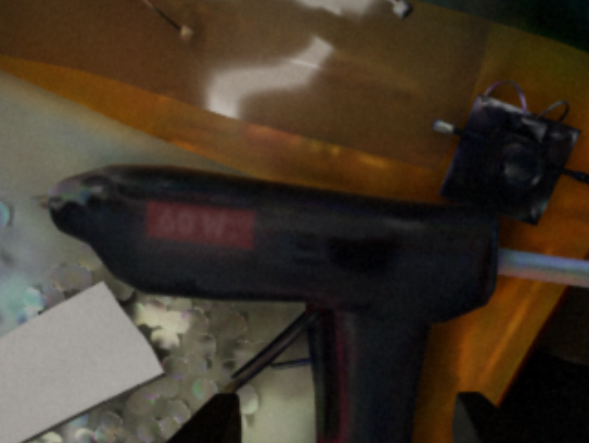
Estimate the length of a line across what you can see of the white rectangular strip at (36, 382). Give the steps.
Physical size ≈ 5.3 cm
Edges: (11, 332), (58, 427)
Apparent size = sqrt((58 - 11)^2 + (427 - 332)^2) = 106 px
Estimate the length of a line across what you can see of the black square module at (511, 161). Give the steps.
Physical size ≈ 5.1 cm
Edges: (474, 101), (543, 211)
Apparent size = sqrt((543 - 474)^2 + (211 - 101)^2) = 130 px
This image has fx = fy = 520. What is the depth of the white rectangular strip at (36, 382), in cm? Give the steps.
Distance from the camera = focal length * physical size / apparent size = 520 * 5.3 / 106 = 26.0 cm
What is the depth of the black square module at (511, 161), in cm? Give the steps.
Distance from the camera = focal length * physical size / apparent size = 520 * 5.1 / 130 = 20.4 cm
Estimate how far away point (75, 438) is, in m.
0.272
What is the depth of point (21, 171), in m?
0.238
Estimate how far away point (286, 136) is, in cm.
21.9
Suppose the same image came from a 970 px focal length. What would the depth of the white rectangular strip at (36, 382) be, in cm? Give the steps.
Distance from the camera = focal length * physical size / apparent size = 970 * 5.3 / 106 = 48.5 cm
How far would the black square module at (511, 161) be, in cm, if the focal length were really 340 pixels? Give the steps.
Distance from the camera = focal length * physical size / apparent size = 340 * 5.1 / 130 = 13.3 cm
